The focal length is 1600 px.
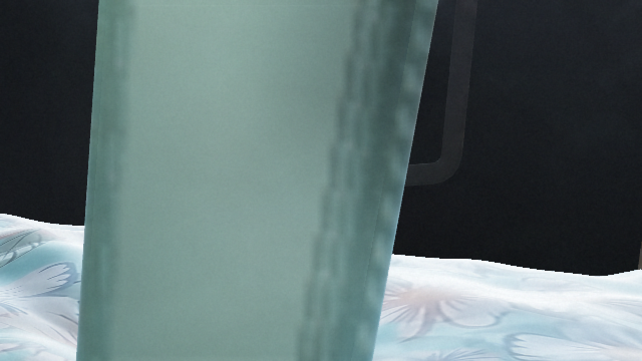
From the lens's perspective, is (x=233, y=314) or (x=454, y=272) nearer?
(x=233, y=314)

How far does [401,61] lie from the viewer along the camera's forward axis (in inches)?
11.11

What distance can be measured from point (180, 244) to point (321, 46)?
4.3 cm

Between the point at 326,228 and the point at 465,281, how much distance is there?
26.8cm

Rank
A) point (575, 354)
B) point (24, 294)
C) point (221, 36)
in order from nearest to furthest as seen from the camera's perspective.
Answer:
1. point (221, 36)
2. point (575, 354)
3. point (24, 294)

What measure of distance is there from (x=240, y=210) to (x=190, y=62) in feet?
0.090

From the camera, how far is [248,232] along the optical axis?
28.3cm

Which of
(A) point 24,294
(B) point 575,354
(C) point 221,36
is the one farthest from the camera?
(A) point 24,294

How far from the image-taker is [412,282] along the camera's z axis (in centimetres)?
52.3

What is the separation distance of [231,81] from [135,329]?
0.048 meters

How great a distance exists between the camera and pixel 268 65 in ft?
0.915

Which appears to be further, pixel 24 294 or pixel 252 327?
pixel 24 294

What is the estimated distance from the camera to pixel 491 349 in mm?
452

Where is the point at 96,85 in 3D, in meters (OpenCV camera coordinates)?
(-0.040, -0.017, 0.283)

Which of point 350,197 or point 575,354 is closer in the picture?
point 350,197

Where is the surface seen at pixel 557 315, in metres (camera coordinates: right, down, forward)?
(0.072, 0.041, 0.488)

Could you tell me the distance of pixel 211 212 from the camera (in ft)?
0.927

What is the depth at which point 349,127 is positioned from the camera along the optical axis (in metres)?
0.280

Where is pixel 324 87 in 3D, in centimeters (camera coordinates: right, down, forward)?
(0.1, -1.6, 27.9)

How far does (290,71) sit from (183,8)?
0.071 ft

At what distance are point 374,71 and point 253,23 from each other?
0.023 meters

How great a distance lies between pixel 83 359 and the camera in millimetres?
289

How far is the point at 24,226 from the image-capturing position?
24.49 inches
